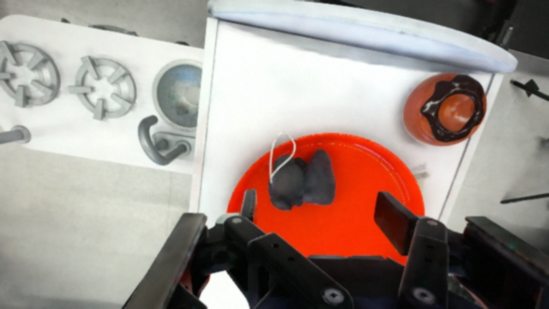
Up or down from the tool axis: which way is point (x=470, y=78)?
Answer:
Up.
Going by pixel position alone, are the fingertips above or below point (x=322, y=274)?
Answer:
Above.
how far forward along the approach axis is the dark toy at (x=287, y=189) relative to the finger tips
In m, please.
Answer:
0.020 metres.
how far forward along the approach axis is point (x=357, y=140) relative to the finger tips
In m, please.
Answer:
0.051 metres.
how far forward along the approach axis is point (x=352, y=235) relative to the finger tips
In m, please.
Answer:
0.059 metres.
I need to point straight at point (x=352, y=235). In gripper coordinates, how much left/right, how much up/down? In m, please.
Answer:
Right by 0.053 metres, then down by 0.069 metres.
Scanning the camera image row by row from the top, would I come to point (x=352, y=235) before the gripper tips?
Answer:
No.
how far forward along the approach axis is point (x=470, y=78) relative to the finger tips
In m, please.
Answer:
0.040 metres.
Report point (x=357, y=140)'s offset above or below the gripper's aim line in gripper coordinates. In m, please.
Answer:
Up by 0.030 metres.
